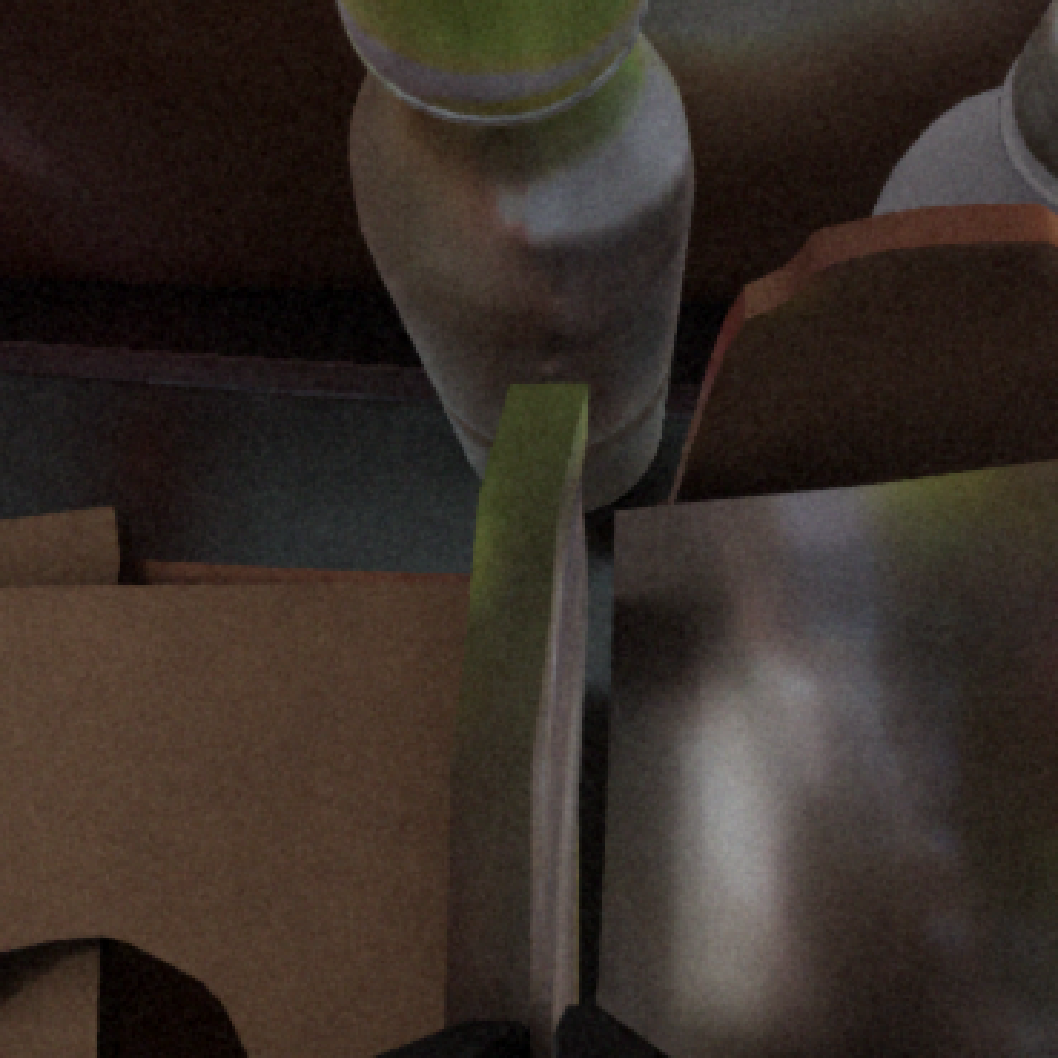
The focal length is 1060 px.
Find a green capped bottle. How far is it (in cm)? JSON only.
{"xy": [511, 205], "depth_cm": 13.7}
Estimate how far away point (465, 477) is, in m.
0.278
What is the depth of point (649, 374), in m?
0.199
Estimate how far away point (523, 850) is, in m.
0.075
